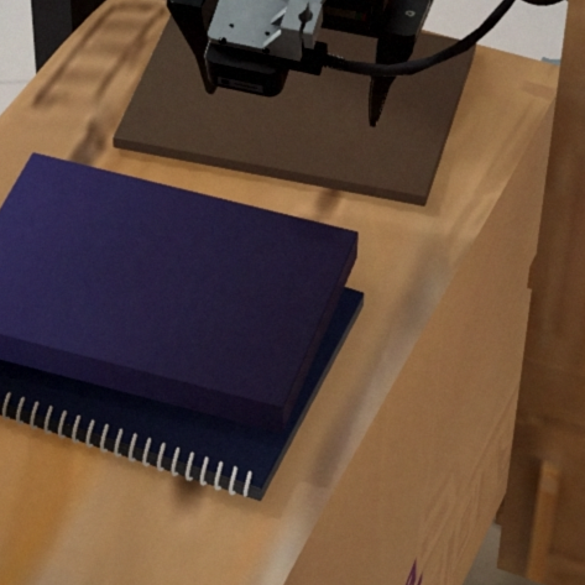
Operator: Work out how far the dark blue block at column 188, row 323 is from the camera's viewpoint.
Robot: 1.34 meters.
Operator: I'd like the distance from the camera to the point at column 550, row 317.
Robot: 1.58 meters.
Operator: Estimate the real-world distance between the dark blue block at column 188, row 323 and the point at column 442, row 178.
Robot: 0.22 meters.
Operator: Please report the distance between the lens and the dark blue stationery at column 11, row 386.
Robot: 1.33 meters.
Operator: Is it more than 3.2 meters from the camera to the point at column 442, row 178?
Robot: Nope.
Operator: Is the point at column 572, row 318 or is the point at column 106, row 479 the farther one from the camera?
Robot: The point at column 572, row 318.
